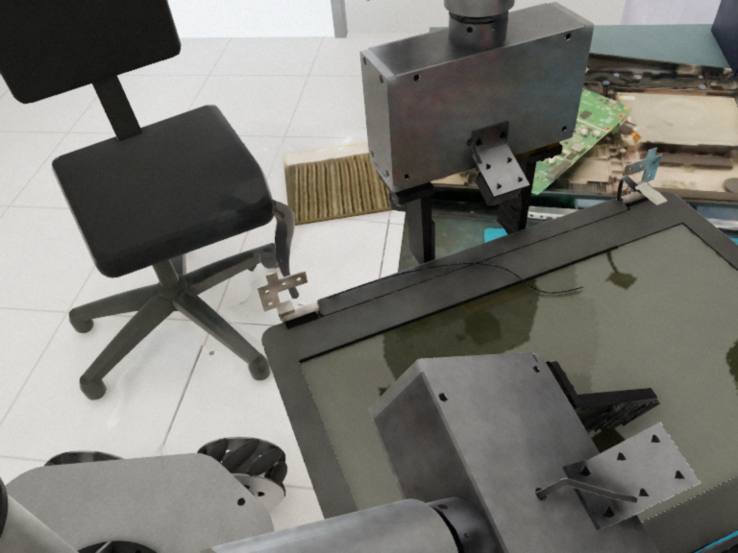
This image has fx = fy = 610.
Q: Which object lies further away from the lens, the black office chair at column 125, row 222 or the black screen panel at column 304, row 341?
A: the black screen panel
B: the black office chair
A: B: the black office chair
Q: Which of these two is further from the camera: the spot at column 463, row 353, the spot at column 530, row 498?
A: the spot at column 530, row 498
B: the spot at column 463, row 353
A: B: the spot at column 463, row 353
Q: Distance of the spot at column 531, row 312 from the lens?
A: 0.44 metres
B: 0.83 metres
A: A: 0.44 metres
Q: What's the distance from my viewpoint to the spot at column 184, row 230?
A: 0.78 metres
B: 1.24 metres
C: 1.96 metres
D: 0.49 metres
A: B: 1.24 metres
Q: Tell me the distance between the black screen panel at column 304, row 341 and the black office chair at column 125, row 222.
A: 1.83 metres
B: 0.96 metres
A: B: 0.96 metres
Q: I'd like the distance from the camera to the spot at column 332, row 458.
A: 0.37 metres
B: 0.70 metres
C: 0.20 metres
A: A: 0.37 metres
Q: Work out which of the spot at column 372, row 211 and the spot at column 82, row 47 is closer to the camera.
A: the spot at column 82, row 47
B: the spot at column 372, row 211
A: A: the spot at column 82, row 47
